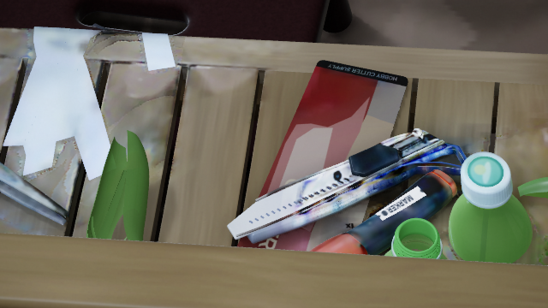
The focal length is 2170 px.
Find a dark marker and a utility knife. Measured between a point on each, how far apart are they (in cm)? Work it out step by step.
Dark marker: at (377, 238), depth ≈ 130.9 cm
Utility knife: at (314, 195), depth ≈ 133.4 cm
Difference in the image plane ≈ 4.5 cm
Depth difference = 133.4 - 130.9 = 2.5 cm
Distance = sqrt(difference in the image plane^2 + depth difference^2) = sqrt(4.5^2 + 2.5^2) = 5.1 cm
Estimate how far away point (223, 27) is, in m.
1.710
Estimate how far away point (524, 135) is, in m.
1.367
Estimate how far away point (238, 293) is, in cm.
79.4
